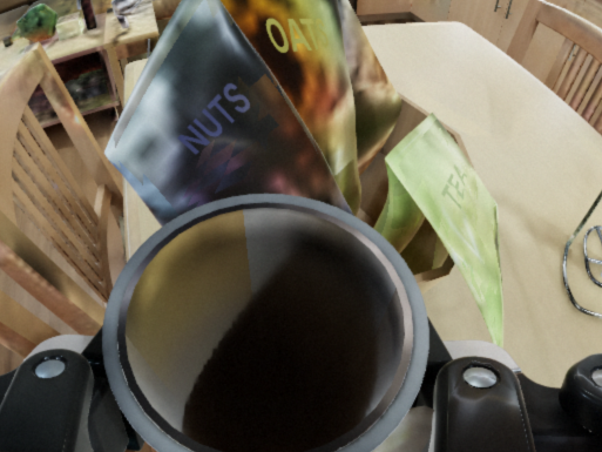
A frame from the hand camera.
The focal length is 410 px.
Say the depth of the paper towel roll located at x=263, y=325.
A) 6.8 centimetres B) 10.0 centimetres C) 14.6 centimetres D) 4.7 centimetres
B)
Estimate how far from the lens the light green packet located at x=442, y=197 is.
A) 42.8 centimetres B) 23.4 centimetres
B)
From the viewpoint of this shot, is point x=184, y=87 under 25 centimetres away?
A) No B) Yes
B)
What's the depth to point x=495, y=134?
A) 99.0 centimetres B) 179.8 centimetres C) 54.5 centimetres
C)
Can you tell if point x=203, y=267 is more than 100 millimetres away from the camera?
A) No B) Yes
A)
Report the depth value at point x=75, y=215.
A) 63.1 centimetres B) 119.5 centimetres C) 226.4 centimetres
A)
